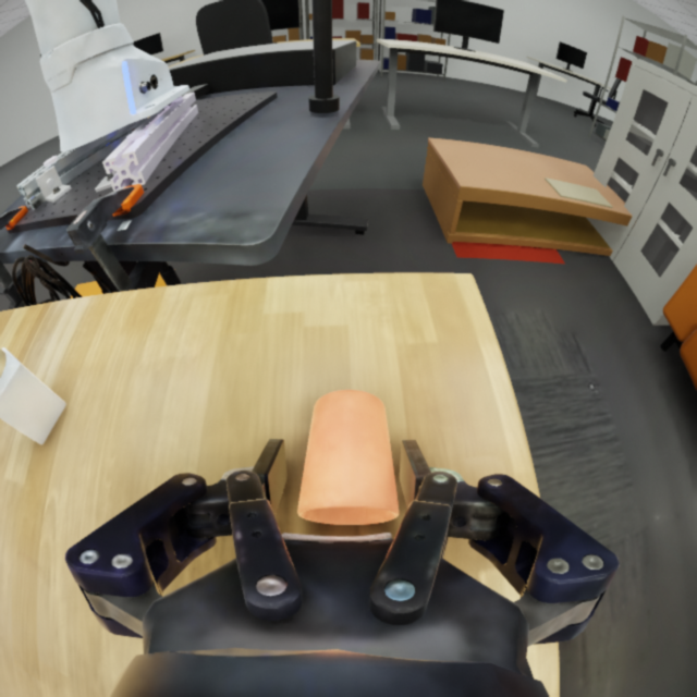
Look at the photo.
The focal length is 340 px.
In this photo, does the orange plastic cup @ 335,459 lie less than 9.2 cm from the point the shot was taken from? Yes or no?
No.
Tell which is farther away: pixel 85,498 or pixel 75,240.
Pixel 75,240.
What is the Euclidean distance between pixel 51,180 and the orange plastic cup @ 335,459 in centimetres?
Approximately 52.7 cm.
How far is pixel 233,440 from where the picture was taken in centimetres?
Approximately 16.4 cm.
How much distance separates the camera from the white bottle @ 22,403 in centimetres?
Approximately 13.3 cm.
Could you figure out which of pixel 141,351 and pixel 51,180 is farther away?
Pixel 51,180.
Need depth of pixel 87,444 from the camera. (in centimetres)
Approximately 15.7 cm.
